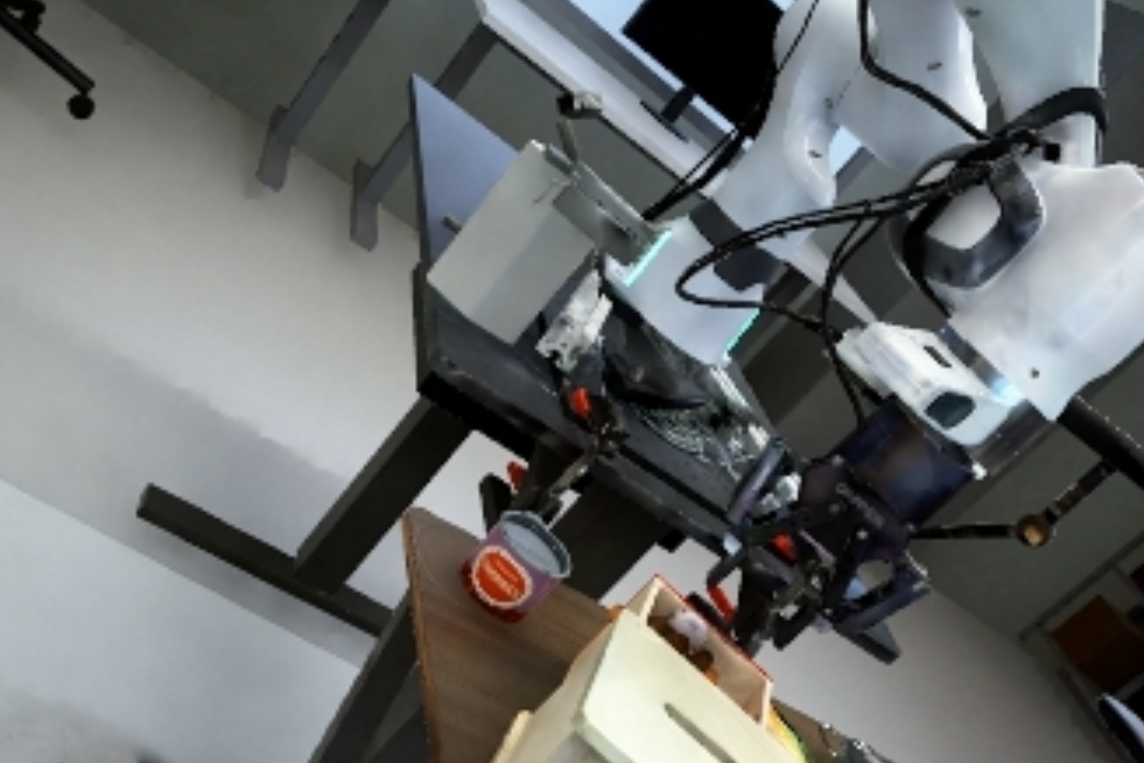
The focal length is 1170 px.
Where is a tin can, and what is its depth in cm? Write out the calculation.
Pixel: (516, 575)
Edge pixels: (486, 539), (545, 597)
Size in pixels = √((545 - 486)² + (597 - 539)²) = 83 px
Actual size ≈ 6.0 cm
Distance from the camera = focal length · actual size / size in pixels = 1170 · 6.0 / 83 = 84.6 cm
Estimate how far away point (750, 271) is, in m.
1.268
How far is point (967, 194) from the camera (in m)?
0.704
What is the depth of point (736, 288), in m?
1.276
